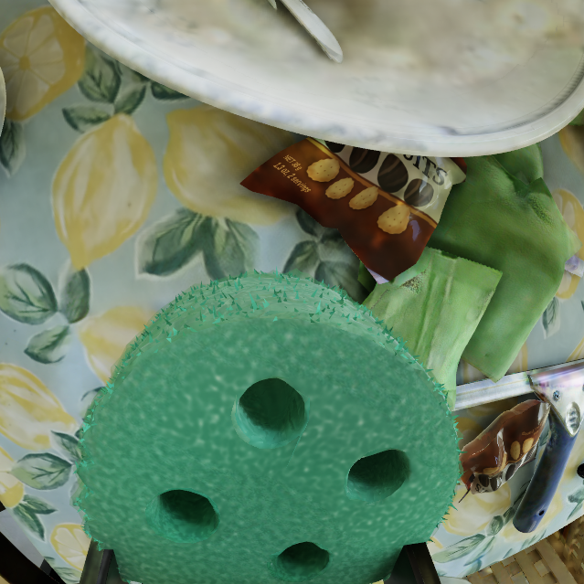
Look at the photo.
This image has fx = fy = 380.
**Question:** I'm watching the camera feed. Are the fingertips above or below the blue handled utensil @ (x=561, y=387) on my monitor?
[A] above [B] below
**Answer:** B

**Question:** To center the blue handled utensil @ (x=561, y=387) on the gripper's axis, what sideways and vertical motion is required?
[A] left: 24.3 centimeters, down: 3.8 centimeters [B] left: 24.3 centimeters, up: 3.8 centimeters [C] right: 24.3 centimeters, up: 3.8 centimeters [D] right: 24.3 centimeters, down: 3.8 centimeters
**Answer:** D

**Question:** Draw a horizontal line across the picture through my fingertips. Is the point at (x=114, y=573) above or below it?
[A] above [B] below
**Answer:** B

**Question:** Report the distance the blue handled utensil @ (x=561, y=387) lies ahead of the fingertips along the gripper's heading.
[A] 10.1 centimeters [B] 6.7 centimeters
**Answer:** A

